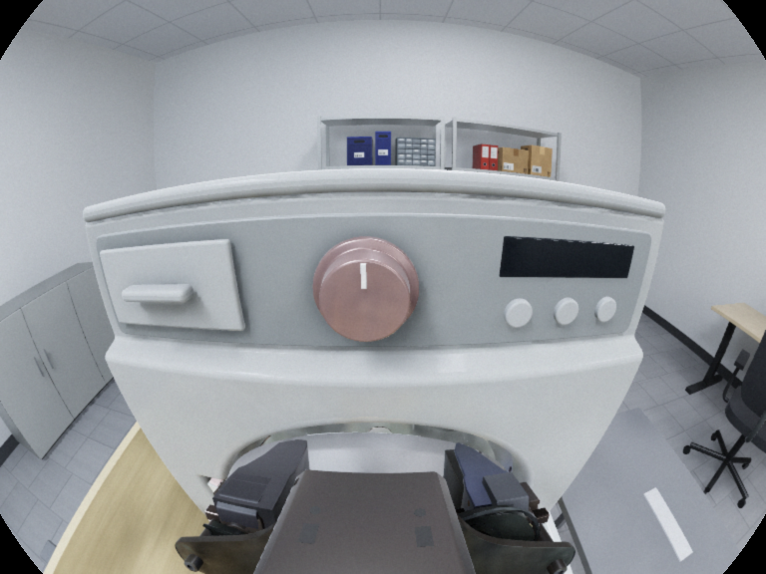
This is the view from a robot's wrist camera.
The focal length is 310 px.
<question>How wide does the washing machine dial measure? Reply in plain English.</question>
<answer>About 46 mm across.</answer>
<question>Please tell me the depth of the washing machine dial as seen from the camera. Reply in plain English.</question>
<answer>Maybe 123 mm.</answer>
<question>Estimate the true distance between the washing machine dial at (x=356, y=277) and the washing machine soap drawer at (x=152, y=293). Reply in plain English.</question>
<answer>My estimate is 110 mm.</answer>
